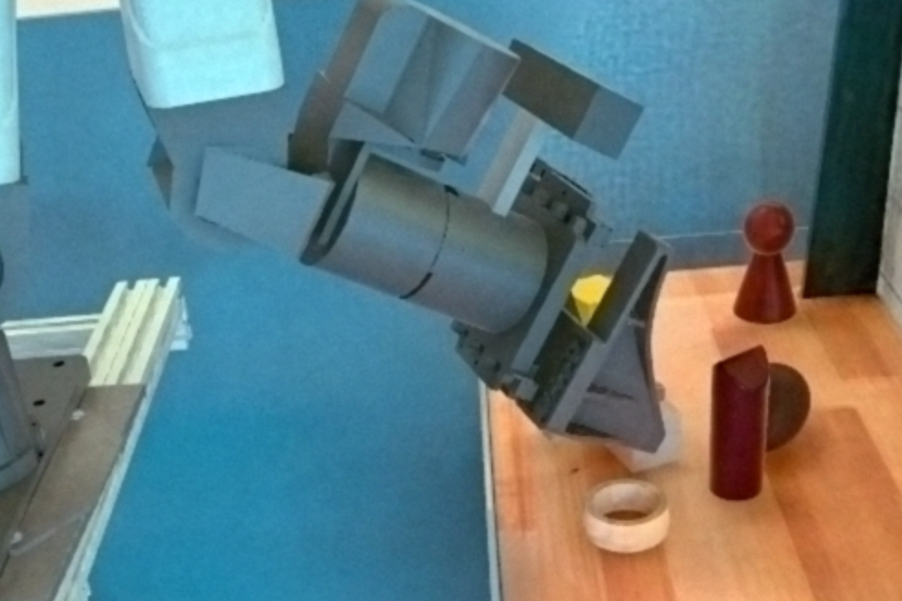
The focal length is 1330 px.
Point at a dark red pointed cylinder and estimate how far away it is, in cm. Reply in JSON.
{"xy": [741, 407], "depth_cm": 63.4}
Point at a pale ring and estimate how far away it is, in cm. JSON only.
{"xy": [659, 510], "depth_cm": 63.7}
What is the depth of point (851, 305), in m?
0.827
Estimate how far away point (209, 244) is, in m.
0.554
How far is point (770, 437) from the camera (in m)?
0.674
